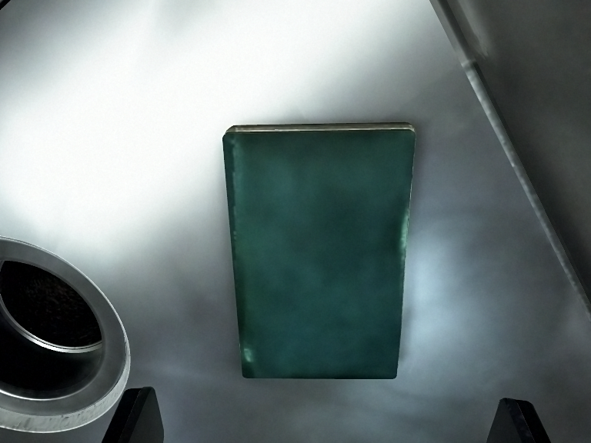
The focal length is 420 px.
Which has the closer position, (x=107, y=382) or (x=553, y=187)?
(x=553, y=187)

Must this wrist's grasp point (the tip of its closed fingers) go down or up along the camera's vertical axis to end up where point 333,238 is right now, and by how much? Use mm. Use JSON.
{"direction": "up", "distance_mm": 39}

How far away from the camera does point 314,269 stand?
7.04 inches

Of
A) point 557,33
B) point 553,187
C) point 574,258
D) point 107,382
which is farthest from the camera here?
point 107,382

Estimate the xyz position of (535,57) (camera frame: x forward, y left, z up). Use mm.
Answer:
(115, -66, 45)

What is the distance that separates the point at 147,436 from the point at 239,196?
92mm

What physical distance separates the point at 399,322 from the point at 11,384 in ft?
0.740

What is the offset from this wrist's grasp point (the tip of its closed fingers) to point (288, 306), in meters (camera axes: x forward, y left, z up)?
(0.065, 0.008, 0.008)

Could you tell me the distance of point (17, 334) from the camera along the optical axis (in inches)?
10.60

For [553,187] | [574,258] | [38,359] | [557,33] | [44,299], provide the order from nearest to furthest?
[557,33] → [553,187] → [574,258] → [38,359] → [44,299]

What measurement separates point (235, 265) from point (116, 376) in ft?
0.371

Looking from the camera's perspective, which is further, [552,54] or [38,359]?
[38,359]

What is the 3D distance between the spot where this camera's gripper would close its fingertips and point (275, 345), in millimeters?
75

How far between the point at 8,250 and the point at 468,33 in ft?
0.741

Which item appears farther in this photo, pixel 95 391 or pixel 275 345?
pixel 95 391

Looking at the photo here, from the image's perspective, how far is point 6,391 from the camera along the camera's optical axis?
241 millimetres

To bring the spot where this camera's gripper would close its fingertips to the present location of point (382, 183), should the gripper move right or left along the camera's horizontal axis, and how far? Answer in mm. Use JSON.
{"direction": "right", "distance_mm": 29}

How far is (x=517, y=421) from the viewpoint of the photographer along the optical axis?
0.096m

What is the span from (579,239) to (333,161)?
100 mm

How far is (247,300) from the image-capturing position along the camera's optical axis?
185 millimetres

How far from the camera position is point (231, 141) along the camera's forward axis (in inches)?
6.30

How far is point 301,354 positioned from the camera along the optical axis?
19.5cm

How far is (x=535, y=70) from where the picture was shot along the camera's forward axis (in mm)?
119

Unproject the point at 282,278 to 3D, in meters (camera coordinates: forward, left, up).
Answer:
(0.181, 0.005, -0.024)

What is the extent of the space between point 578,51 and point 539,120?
4.1 centimetres

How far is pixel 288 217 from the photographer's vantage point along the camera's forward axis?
17.0 cm

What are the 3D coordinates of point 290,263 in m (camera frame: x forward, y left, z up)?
(0.178, 0.002, -0.018)
